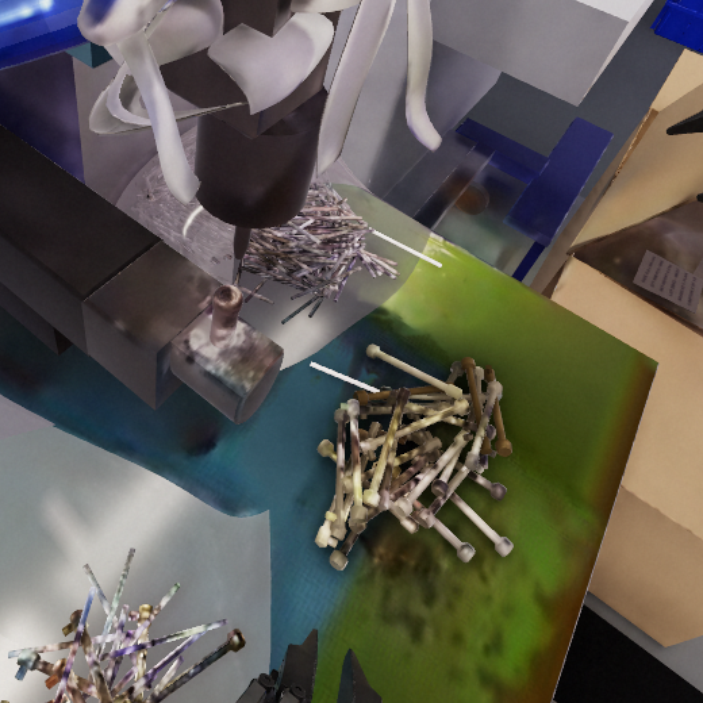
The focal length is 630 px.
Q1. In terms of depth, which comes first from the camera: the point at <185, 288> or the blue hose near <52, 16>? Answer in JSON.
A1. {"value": "blue hose near <52, 16>"}

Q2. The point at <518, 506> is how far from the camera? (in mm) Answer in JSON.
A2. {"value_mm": 512}

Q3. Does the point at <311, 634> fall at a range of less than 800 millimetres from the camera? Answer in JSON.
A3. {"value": true}

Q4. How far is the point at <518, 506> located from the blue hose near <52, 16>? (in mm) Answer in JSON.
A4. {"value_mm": 463}

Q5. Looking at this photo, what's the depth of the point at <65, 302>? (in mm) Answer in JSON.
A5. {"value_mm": 378}

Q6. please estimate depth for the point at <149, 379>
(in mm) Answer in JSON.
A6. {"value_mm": 374}

